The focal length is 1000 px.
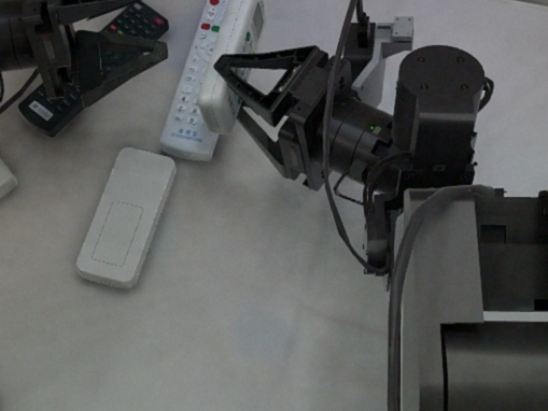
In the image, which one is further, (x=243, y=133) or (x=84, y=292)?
(x=243, y=133)

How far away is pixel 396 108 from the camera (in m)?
0.683

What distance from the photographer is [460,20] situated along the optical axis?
39.52 inches

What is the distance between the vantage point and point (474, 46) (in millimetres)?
990

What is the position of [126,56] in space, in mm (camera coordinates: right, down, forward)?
(-143, -144, 969)

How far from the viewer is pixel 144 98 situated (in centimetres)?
96.7

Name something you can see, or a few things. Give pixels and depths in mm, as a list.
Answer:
- white remote (251,18): 813 mm

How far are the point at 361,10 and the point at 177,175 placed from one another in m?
0.259

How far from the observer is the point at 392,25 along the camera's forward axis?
30.93 inches

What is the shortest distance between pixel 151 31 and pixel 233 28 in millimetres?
205

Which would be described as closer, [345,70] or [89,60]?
[345,70]

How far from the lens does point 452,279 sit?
0.438m

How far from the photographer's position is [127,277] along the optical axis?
864 mm

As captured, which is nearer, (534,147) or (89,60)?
(89,60)

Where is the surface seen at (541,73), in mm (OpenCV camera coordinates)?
(258, -127, 975)

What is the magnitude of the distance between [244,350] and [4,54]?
0.314 m

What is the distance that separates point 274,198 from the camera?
3.010 ft

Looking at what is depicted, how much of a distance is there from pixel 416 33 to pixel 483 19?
0.070 metres
